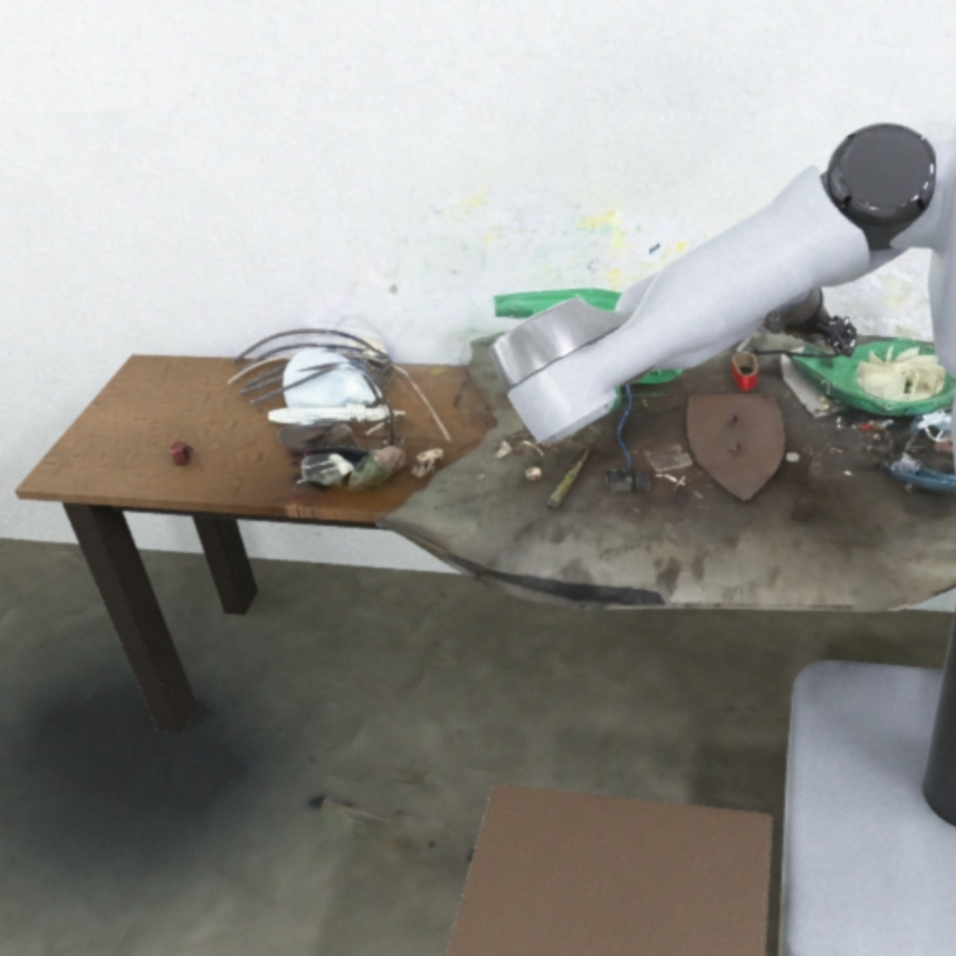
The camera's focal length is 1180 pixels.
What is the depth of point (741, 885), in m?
1.396
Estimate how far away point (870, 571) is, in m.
1.536
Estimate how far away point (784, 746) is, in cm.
199.9
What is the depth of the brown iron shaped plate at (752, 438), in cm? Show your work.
Physical size ≈ 13.2 cm
Edges: (692, 448), (783, 448)
Size in pixels = 783 - 692 = 91 px
Depth = focal length × physical size / size in pixels = 1180 × 13.2 / 91 = 171.2 cm
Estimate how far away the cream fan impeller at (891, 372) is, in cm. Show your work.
Physical size ≈ 12.6 cm
Edges: (858, 371), (944, 376)
Size in pixels = √((944 - 858)² + (376 - 371)²) = 86 px
Depth = focal length × physical size / size in pixels = 1180 × 12.6 / 86 = 172.9 cm
